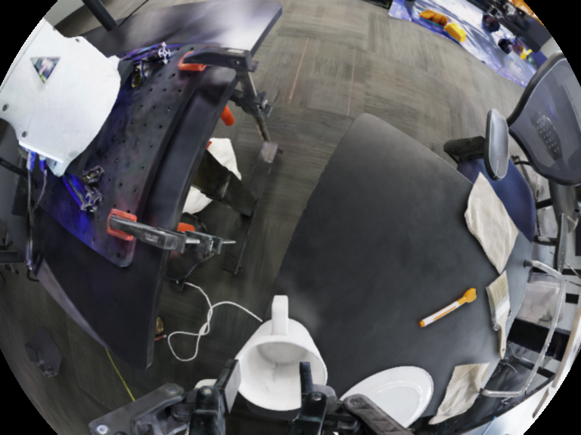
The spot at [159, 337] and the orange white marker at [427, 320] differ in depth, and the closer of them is the orange white marker at [427, 320].
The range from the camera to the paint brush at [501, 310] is 9.6in.
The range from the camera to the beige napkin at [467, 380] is 9.4in.
